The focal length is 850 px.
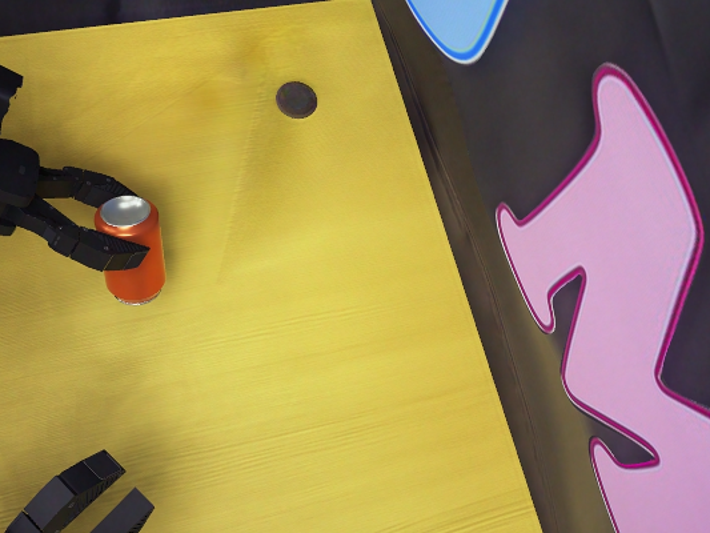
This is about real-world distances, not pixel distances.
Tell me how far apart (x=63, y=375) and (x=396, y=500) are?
1.366 ft

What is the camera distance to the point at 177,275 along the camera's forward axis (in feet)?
3.414

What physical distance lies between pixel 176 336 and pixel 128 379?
7.5 cm

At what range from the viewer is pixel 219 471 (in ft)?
3.196

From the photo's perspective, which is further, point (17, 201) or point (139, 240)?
point (139, 240)

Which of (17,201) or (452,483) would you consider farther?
(452,483)

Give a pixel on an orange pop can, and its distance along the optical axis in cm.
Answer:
(141, 291), 91.3 cm

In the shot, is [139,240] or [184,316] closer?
[139,240]

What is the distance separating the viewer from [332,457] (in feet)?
3.303

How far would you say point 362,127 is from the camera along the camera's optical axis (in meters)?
1.165

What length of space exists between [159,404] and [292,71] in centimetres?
49.1

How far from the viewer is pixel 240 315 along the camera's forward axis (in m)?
1.041

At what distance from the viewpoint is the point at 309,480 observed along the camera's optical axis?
0.992 metres

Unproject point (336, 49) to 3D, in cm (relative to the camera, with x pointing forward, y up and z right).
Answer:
(119.7, 30.6, -2.6)

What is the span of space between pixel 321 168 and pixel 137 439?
42.0cm

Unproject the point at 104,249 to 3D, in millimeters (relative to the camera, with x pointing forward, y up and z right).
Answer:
(831, 16, -247)

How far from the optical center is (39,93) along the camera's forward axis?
1.081 m

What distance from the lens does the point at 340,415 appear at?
102.6 centimetres
